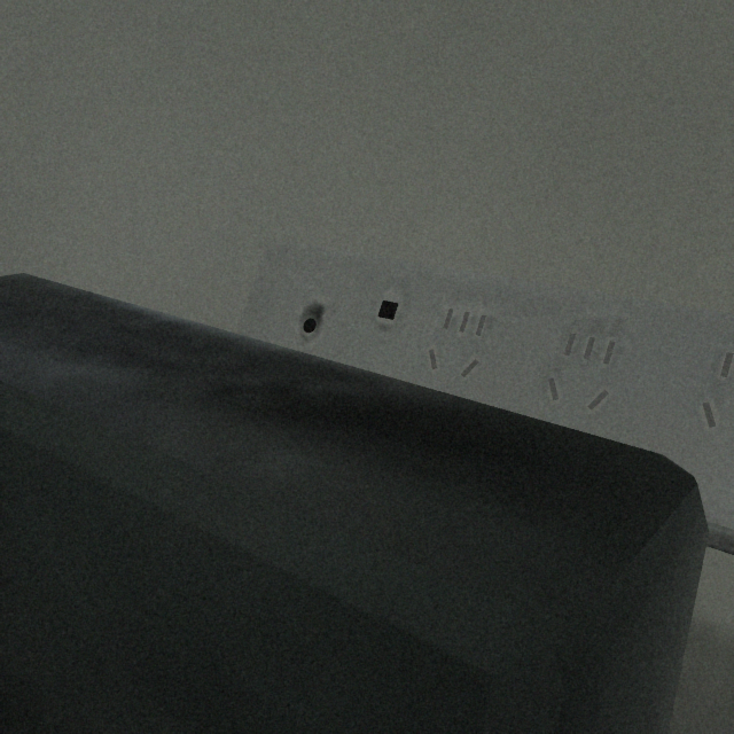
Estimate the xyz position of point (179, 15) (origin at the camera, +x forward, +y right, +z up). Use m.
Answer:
(0.391, -0.093, 0.175)

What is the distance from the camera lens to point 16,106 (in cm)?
44.7

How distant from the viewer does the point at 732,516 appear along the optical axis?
8.31 inches

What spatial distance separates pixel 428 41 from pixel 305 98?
58mm

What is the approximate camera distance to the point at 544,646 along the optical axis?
0.220ft

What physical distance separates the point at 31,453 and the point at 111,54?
14.18 inches

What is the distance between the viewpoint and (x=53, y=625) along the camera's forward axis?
0.12 metres

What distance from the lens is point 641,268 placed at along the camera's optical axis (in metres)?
0.24

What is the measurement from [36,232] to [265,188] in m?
0.15

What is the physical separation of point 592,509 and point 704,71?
0.702 ft

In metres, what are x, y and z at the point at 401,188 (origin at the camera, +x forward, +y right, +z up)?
(0.295, 0.013, 0.067)

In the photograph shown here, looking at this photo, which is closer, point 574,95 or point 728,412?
point 728,412

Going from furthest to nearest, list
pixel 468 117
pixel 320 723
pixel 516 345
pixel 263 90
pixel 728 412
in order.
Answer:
1. pixel 263 90
2. pixel 468 117
3. pixel 516 345
4. pixel 728 412
5. pixel 320 723

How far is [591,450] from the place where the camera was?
95 millimetres

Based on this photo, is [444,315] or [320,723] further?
[444,315]

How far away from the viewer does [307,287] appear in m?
0.30

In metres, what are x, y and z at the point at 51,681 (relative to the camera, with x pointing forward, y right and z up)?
(0.123, -0.050, -0.049)

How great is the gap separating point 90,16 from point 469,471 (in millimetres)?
432

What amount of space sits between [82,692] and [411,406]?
0.217 feet

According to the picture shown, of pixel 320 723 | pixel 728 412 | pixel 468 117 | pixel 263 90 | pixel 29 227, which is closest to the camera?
pixel 320 723

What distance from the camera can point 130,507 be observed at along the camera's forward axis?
0.321 feet

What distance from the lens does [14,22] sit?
1.549 ft
